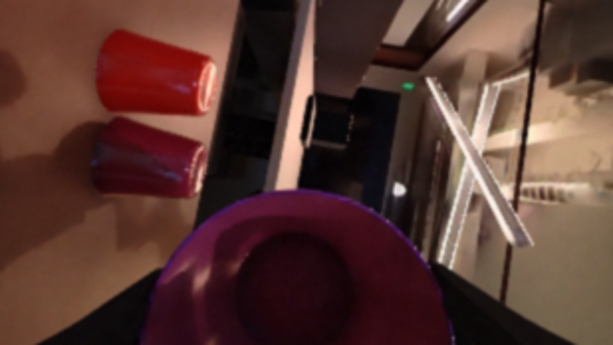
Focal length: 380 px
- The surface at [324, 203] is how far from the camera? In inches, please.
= 4.2
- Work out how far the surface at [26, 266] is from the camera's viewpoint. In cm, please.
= 26.5
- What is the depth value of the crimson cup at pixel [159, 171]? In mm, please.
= 321
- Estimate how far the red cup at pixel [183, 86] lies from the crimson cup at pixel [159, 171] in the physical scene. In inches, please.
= 3.0
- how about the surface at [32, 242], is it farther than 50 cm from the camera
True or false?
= False.
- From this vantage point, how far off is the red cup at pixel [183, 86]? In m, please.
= 0.300
